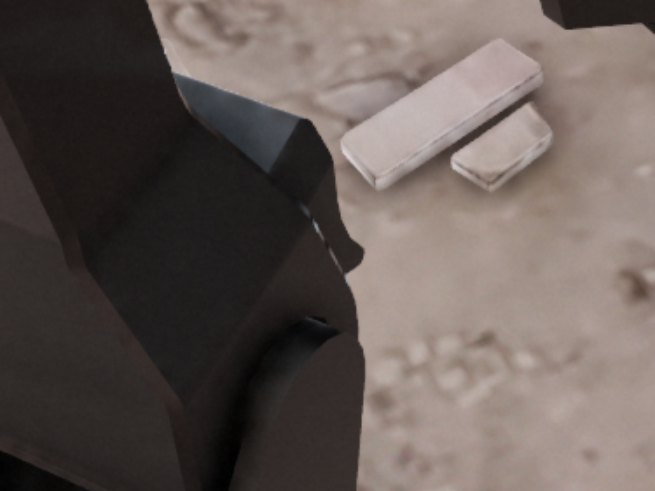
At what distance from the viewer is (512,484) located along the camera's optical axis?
50.8 centimetres

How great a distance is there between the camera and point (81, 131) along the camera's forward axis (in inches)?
12.85

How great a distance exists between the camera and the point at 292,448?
1.243 feet

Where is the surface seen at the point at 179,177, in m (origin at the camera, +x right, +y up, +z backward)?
(-0.025, 0.011, -0.352)

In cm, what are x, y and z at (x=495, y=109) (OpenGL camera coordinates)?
(4.7, 3.8, -58.5)

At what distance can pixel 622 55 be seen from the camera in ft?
1.96

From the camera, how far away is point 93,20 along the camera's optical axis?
31.9 centimetres

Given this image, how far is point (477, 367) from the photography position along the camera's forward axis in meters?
0.53

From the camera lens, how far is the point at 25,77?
309mm

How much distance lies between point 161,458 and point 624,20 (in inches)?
6.38

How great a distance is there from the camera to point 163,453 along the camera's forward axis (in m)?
0.36
